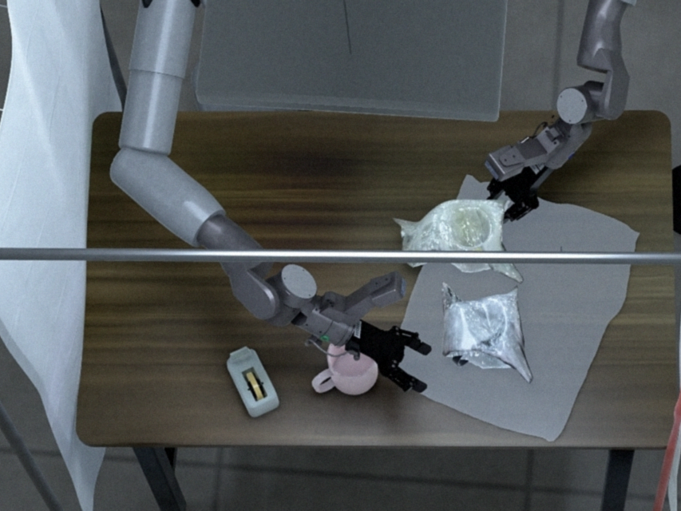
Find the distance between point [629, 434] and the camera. 14.8 ft.
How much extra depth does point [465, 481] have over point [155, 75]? 3.1 ft.
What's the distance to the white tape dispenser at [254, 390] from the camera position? 14.9 ft.
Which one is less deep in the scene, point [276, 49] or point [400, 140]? Point [276, 49].
